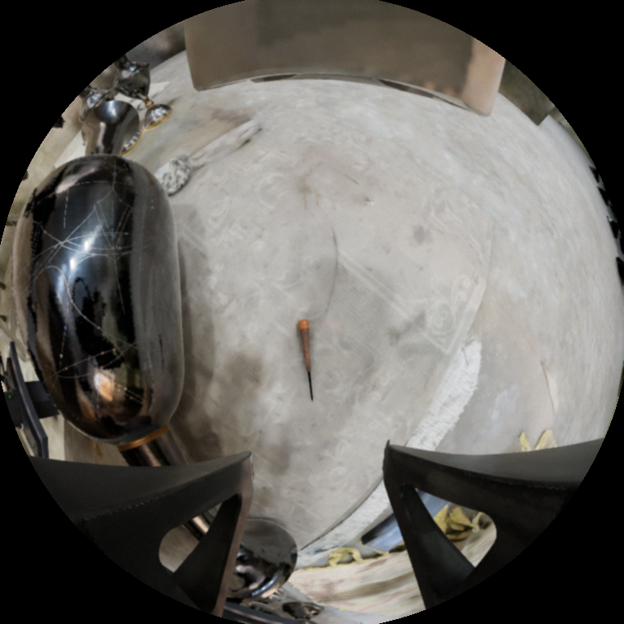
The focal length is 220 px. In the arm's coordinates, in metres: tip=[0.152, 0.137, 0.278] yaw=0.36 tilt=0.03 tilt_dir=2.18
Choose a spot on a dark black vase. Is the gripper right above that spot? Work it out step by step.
Dark black vase: pixel (86, 333)
Where the gripper would land: (315, 377)
Error right in the image ~ -0.157 m
Error up in the image ~ 0.044 m
Image right, in the arm's axes = (cos(yaw), sin(yaw)) = (cos(0.36), sin(0.36)) = (0.936, 0.352)
Image up, in the arm's axes = (-sin(yaw), cos(yaw)) = (-0.352, 0.936)
Move = error right * image right + error up * image up = -0.157 * (0.936, 0.352) + 0.044 * (-0.352, 0.936) = (-0.162, -0.014) m
New position = tip + move = (0.152, 0.137) + (-0.162, -0.014) = (-0.010, 0.123) m
Length of the move = sqrt((-0.162)**2 + (-0.014)**2) = 0.163 m
Lined up (within 0.02 m)? 0.163 >= 0.02, so no
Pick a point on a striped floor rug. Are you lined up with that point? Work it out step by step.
Striped floor rug: pixel (356, 556)
Where the gripper would land: (315, 377)
Error right in the image ~ 0.077 m
Error up in the image ~ -0.369 m
Image right, in the arm's axes = (cos(yaw), sin(yaw)) = (cos(0.36), sin(0.36)) = (0.936, 0.352)
Image up, in the arm's axes = (-sin(yaw), cos(yaw)) = (-0.352, 0.936)
Move = error right * image right + error up * image up = 0.077 * (0.936, 0.352) + (-0.369) * (-0.352, 0.936) = (0.202, -0.318) m
New position = tip + move = (0.152, 0.137) + (0.202, -0.318) = (0.354, -0.181) m
Length of the move = sqrt(0.202**2 + (-0.318)**2) = 0.377 m
Lined up (within 0.02 m)? 0.377 >= 0.02, so no
